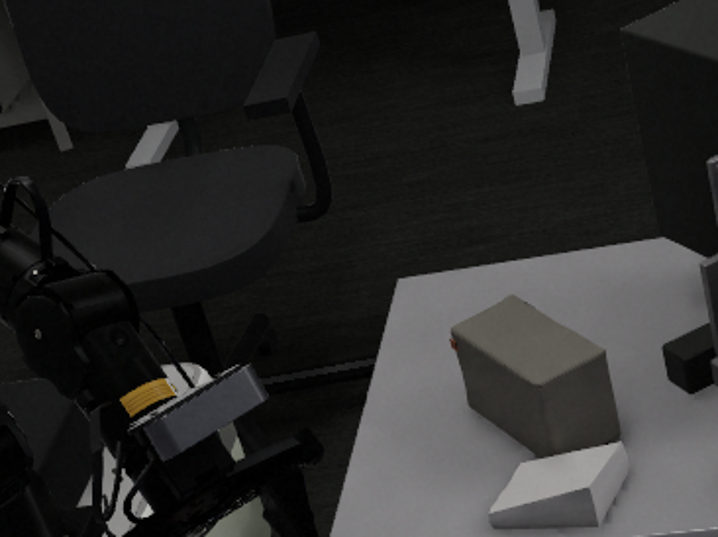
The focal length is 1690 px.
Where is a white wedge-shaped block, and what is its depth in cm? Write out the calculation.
Location: (530, 504)
Opposite edges: (490, 508), (623, 480)
Size in the image = sqrt((623 - 490)^2 + (508 - 480)^2) = 136 px
Actual size ≈ 14.2 cm
Distance from the camera = focal length * actual size / size in the image = 1690 * 14.2 / 136 = 176.5 cm
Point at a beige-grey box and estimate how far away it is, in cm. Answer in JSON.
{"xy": [567, 400], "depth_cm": 179.8}
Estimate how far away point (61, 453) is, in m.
1.95
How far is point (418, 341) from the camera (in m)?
2.15
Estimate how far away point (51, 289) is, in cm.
106.1
